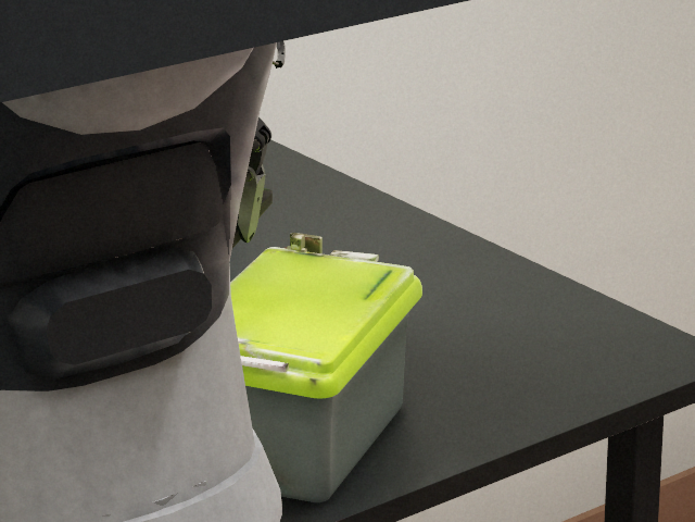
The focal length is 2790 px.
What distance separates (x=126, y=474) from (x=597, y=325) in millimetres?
867

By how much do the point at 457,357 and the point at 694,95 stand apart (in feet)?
3.374

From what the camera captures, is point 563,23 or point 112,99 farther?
point 563,23

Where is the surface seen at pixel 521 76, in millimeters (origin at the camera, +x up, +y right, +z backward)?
(185, 175, -2801)

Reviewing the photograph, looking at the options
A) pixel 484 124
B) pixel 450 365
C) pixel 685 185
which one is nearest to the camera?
pixel 450 365

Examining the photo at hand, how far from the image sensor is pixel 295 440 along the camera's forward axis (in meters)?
1.803

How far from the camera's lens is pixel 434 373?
1.998 meters

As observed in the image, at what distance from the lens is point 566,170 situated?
113.66 inches

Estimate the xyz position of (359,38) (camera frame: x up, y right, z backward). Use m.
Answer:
(0.211, 0.012, -2.646)

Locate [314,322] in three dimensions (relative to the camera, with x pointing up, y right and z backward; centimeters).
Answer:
(-4.0, -2.2, -182.5)

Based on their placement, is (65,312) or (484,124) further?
(484,124)

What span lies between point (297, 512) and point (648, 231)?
1259 millimetres

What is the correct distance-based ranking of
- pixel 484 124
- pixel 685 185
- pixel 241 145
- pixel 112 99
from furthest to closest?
pixel 685 185
pixel 484 124
pixel 241 145
pixel 112 99

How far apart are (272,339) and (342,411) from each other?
0.221ft

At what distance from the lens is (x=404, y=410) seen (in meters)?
1.944

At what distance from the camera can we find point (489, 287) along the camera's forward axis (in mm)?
2135

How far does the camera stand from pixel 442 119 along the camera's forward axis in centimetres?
274.9

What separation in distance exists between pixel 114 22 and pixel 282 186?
1.226m

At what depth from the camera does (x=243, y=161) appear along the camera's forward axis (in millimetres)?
1282

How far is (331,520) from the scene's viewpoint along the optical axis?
180.0cm

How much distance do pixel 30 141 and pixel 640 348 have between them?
0.939 metres

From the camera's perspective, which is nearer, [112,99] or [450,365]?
[112,99]

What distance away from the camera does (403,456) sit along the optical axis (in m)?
1.881
